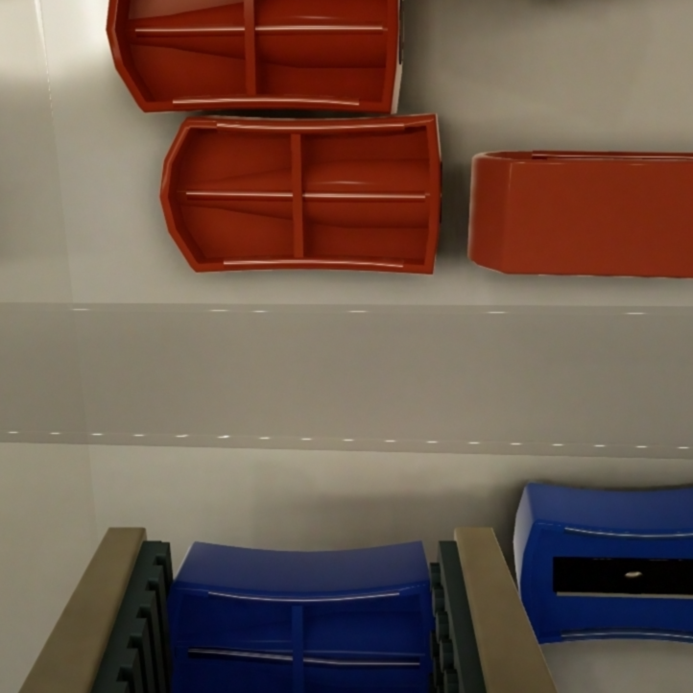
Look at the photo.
The camera sees the red sharpener at (522,209) at a depth of 10.3cm.
Measured from the camera, the surface at (628,587) is 12.2cm away.
The distance from the camera to the surface at (183,86) is 11.3cm.
The red sharpener at (522,209) and the surface at (260,129) sit about 3.4cm from each other.
distance from the surface at (628,587) to the surface at (183,86) is roughly 9.1cm
